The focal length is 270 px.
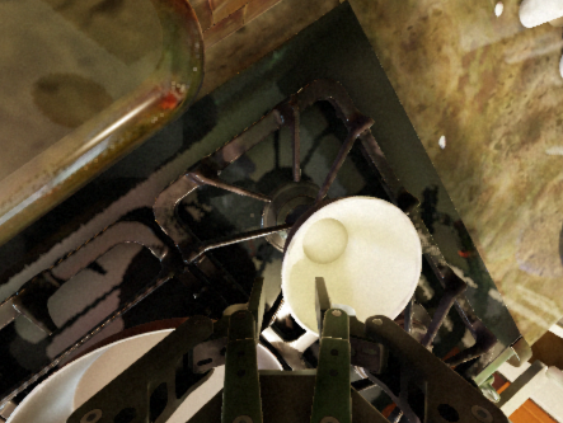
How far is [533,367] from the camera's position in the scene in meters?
0.648

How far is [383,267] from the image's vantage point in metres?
0.247

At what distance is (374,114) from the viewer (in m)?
0.301

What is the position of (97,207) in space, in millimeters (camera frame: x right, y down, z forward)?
(-176, -7, 271)

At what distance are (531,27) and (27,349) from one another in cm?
68.7

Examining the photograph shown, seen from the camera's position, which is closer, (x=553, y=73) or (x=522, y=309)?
(x=553, y=73)

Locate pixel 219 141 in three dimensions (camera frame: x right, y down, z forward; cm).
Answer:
(-6.2, -7.5, 27.6)

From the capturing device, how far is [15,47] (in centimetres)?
9.7

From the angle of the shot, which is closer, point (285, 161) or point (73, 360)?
point (73, 360)

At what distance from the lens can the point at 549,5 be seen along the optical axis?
10.89 inches

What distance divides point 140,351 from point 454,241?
384 millimetres

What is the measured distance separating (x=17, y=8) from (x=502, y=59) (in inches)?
18.11

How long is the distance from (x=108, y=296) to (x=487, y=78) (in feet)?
1.678

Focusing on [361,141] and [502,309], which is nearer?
[361,141]

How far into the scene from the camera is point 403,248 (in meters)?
0.227

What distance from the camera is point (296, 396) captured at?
0.100 m

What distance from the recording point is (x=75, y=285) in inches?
11.28
